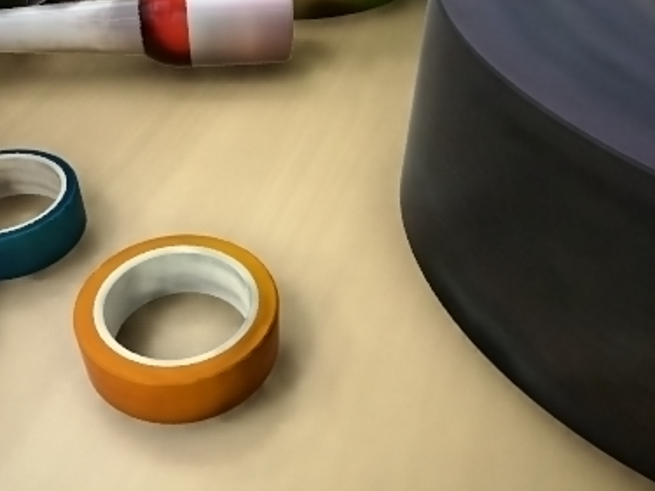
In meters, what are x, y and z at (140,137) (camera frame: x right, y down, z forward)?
(-0.048, -0.028, 0.170)

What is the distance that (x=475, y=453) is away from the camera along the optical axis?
10.8 centimetres

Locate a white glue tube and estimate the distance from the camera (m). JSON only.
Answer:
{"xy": [252, 13], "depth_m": 0.183}

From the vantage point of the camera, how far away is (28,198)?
0.489 feet

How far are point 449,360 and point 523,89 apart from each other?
0.050 meters

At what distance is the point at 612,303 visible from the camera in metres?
0.095

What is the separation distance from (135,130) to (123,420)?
0.088m

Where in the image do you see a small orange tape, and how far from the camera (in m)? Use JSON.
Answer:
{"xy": [177, 380], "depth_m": 0.101}

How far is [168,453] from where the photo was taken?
0.104m

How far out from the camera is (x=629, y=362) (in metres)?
0.097

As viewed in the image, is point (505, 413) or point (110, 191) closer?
point (505, 413)

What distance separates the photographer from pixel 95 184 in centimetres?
15.4

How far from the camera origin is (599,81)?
9.8cm

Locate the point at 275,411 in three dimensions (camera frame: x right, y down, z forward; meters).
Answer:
(-0.009, 0.028, 0.112)

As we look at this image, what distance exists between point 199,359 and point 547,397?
5.7 centimetres

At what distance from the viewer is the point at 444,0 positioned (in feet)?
0.385

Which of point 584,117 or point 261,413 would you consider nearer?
point 584,117

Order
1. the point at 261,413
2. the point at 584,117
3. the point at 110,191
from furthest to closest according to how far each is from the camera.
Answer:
the point at 110,191 → the point at 261,413 → the point at 584,117

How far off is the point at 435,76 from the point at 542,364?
0.052 m
